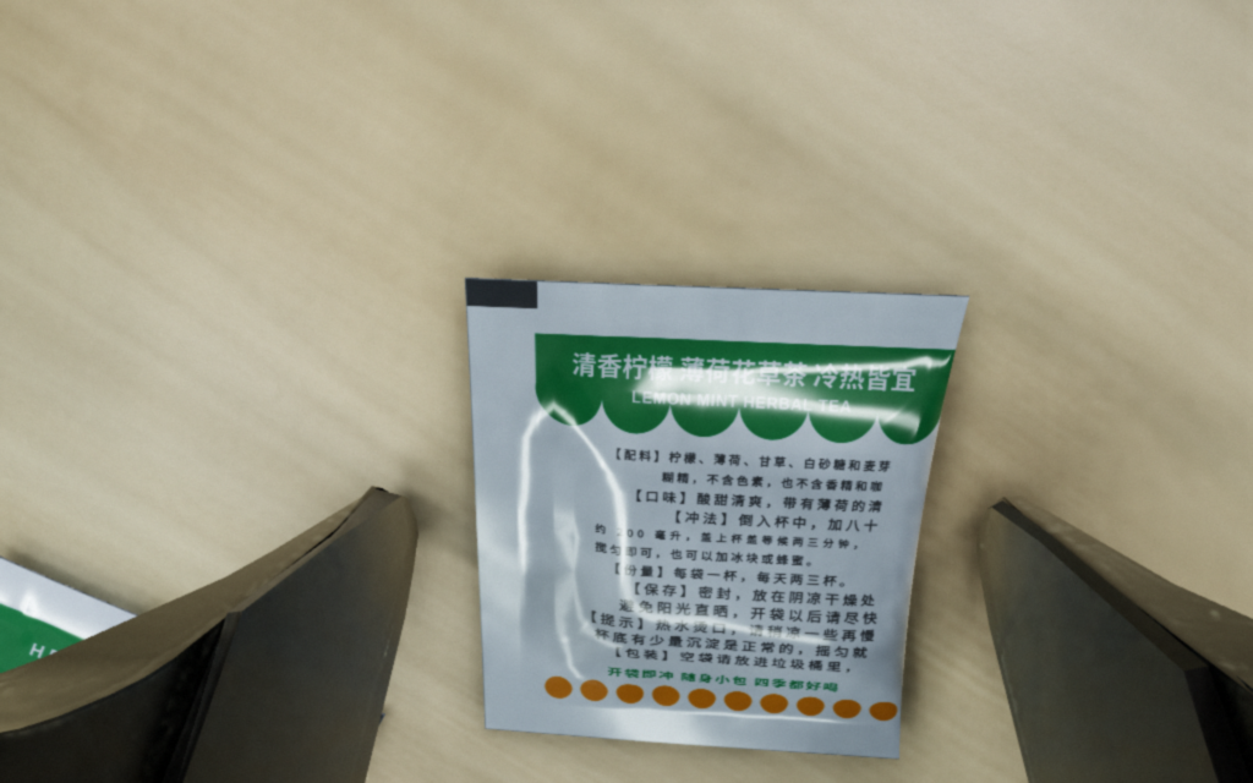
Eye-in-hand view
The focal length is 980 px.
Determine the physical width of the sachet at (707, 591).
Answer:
It's about 6.6 cm across.
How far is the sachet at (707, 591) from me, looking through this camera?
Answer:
Estimated at 14.7 cm.
